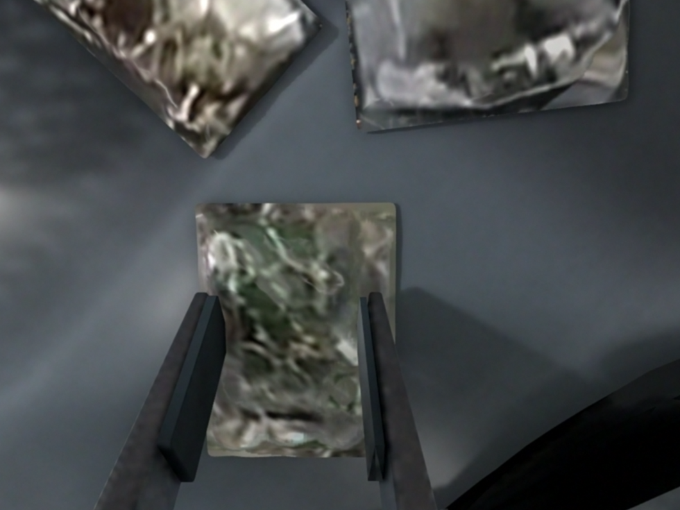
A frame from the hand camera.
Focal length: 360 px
Is the gap between the camera and point (x=271, y=415) smaller than 20 centimetres? True or false?

true

depth from camera for point (x=225, y=305)
(in centimeters)

11.3

What depth does the camera see point (x=401, y=437) at in centimeters?

7.6

Give me the range from the camera to point (x=642, y=383). (in centimeters)

12.0

